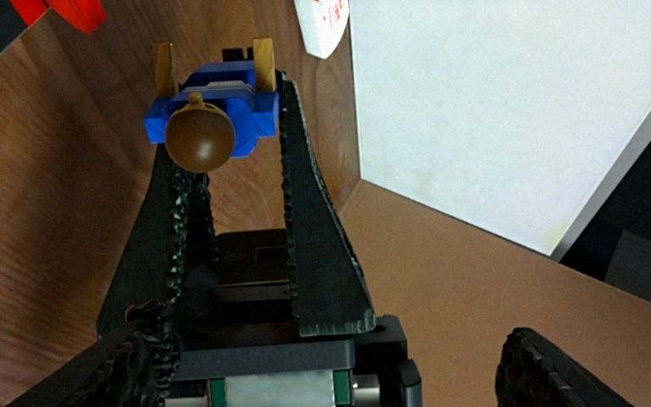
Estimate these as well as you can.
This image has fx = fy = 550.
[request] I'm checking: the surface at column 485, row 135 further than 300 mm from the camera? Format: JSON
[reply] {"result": true}
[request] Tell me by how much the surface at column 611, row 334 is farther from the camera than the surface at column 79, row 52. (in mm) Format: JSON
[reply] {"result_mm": 513}
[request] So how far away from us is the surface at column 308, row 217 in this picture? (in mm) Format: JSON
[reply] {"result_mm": 155}
